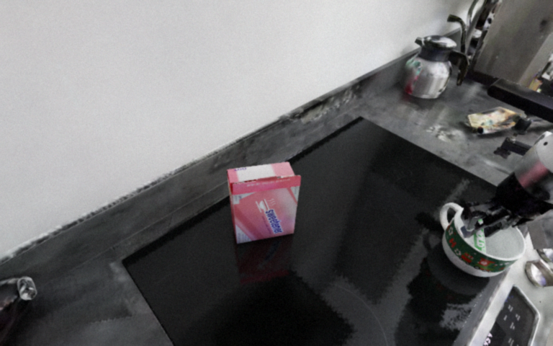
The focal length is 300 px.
Does the camera see the pink sweetener box located at x=266, y=208 at a greater distance than the packet located at x=494, y=119?
=> No.
Nearer to camera: the steel coffee carafe located at x=438, y=69, or the stove knob located at x=545, y=272?
=> The stove knob.
Tell me how far into the scene point x=119, y=237 sits, measured from the camera.
=> Roughly 61.0 centimeters.
What distance is point x=441, y=148 from the camera at?
=> Roughly 89.4 centimeters.
Tell me the distance from the camera to point x=351, y=322.
=> Roughly 51.7 centimeters.
If you stretched a string from point x=497, y=321 straight to the pink sweetener box located at x=266, y=208, how long would it be?
=> Roughly 46.8 centimeters.
how far is it the packet located at x=494, y=119 to the steel coffee carafe located at x=438, y=69
=> Roughly 24.8 centimeters.
Length of the straight line joining point x=435, y=318 and point x=441, y=148?
=> Roughly 53.6 centimeters.
